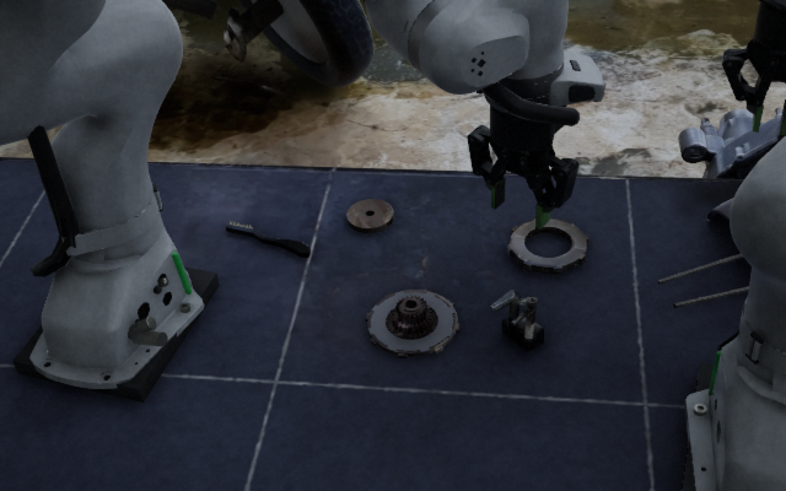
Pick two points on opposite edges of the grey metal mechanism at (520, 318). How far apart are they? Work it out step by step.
Real size ≈ 7.2 cm
Edge pixels: (508, 292), (534, 347)
Size in pixels = sqrt((534 - 508)^2 + (347 - 292)^2) = 61 px
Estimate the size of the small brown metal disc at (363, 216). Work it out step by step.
Real size ≈ 6.6 cm
Edge pixels: (346, 216), (394, 216)
Size in pixels = 394 - 346 = 48 px
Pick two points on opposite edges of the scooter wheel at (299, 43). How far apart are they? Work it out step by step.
Real size ≈ 26.6 cm
Edge pixels: (225, 43), (373, 43)
Size in pixels = 373 - 225 = 148 px
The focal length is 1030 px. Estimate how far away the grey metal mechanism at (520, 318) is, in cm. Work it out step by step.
Depth = focal length * real size / size in pixels = 1030 * 7.2 / 61 = 121.6 cm
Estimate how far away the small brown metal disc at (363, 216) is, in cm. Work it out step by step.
Depth = focal length * real size / size in pixels = 1030 * 6.6 / 48 = 141.6 cm
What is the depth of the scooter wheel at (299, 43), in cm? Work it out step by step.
Depth = focal length * real size / size in pixels = 1030 * 26.6 / 148 = 185.1 cm
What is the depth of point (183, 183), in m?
1.51
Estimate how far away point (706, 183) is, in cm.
143.0
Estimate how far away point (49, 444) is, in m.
1.15
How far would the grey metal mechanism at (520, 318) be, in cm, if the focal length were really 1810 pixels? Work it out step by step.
Depth = focal length * real size / size in pixels = 1810 * 7.2 / 61 = 213.6 cm
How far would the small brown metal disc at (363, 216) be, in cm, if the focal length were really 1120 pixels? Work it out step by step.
Depth = focal length * real size / size in pixels = 1120 * 6.6 / 48 = 154.0 cm
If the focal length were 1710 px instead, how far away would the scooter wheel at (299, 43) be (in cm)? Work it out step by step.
Depth = focal length * real size / size in pixels = 1710 * 26.6 / 148 = 307.3 cm
